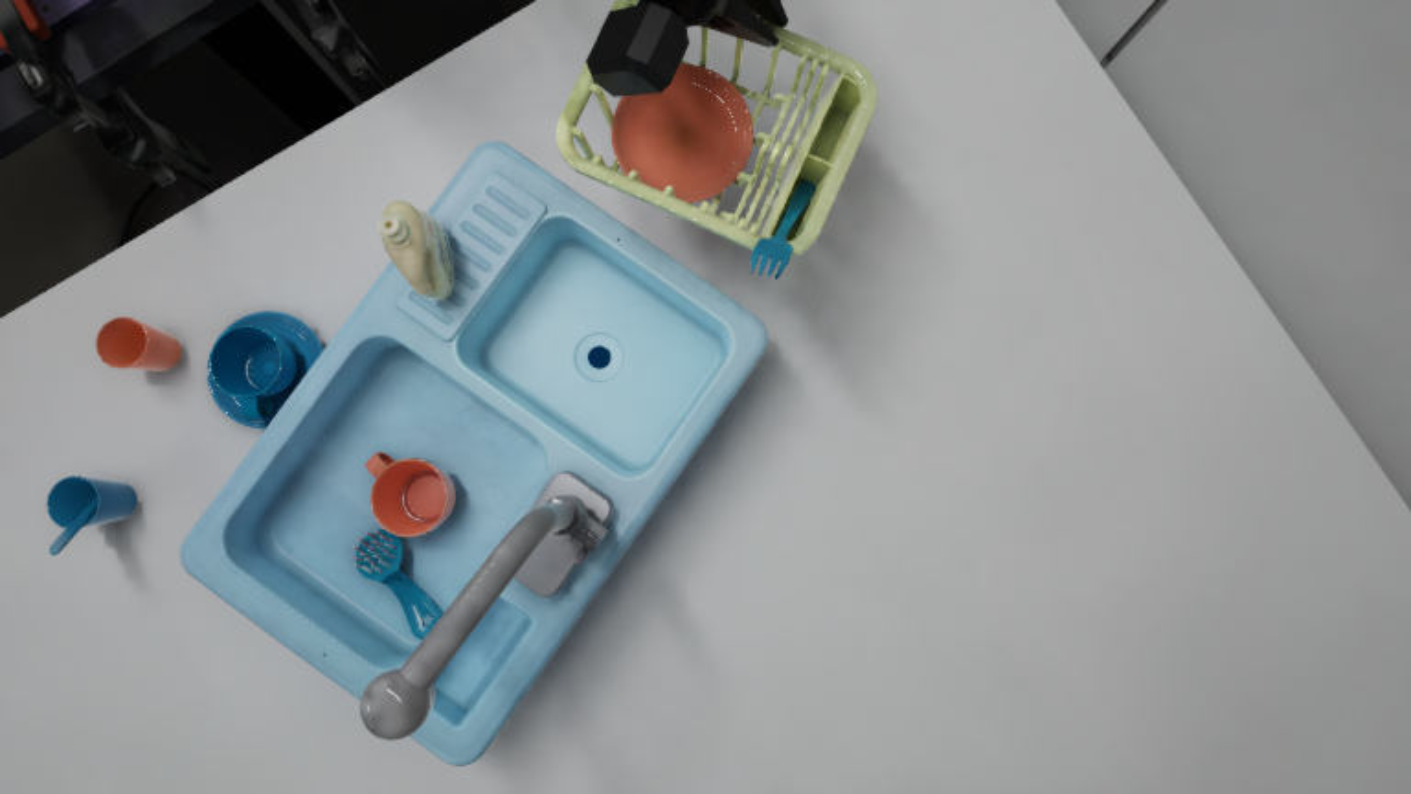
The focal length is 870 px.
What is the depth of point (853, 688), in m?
0.715
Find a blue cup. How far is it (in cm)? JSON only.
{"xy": [68, 504], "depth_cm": 69.6}
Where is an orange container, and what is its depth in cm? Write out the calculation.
Position in the image: (417, 482)
Edges: (371, 494), (455, 494)
Span in the image = 455 − 371 = 84 px
Actual span ≈ 6.3 cm
Depth = focal length × actual span ÷ span in the image = 870 × 6.3 ÷ 84 = 65.2 cm
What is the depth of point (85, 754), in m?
0.711
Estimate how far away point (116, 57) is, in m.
0.646
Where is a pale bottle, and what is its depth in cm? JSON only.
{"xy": [430, 265], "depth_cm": 59.3}
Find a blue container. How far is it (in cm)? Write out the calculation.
Position in the image: (256, 377)
Edges: (224, 332), (275, 393)
Span in the image = √((275 − 224)² + (393 − 332)²) = 80 px
Actual span ≈ 6.2 cm
Depth = focal length × actual span ÷ span in the image = 870 × 6.2 ÷ 80 = 67.4 cm
